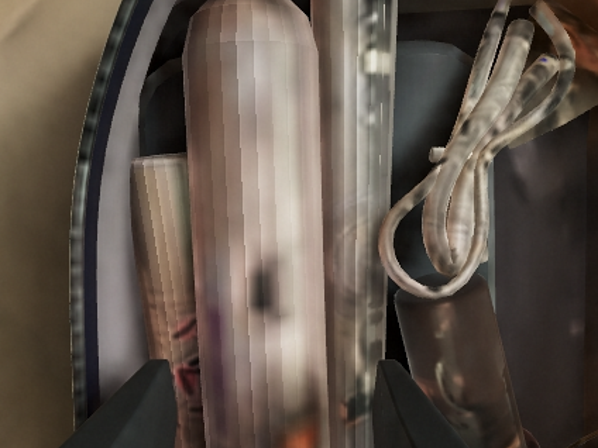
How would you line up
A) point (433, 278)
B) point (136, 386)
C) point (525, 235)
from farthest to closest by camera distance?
point (525, 235), point (433, 278), point (136, 386)

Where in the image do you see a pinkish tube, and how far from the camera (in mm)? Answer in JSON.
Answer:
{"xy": [272, 354], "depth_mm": 92}

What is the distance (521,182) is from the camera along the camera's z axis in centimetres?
13.2

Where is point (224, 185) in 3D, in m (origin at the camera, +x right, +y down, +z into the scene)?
(-0.012, -0.006, 0.090)

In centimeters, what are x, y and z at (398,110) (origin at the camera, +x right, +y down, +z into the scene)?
(2.0, -2.3, 11.3)

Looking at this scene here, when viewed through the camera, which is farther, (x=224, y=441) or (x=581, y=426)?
(x=581, y=426)

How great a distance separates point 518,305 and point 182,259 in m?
0.084

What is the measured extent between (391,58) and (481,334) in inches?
2.07

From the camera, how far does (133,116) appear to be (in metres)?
0.088

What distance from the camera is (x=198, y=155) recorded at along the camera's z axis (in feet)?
0.303

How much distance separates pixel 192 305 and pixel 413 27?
0.251ft

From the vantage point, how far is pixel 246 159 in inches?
3.49

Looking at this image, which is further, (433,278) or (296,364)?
(433,278)

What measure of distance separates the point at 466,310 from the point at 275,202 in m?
0.041

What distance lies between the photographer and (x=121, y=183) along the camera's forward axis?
0.297 feet

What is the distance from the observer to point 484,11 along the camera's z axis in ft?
0.413

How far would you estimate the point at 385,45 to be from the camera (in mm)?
98

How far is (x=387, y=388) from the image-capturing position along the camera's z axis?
79 mm
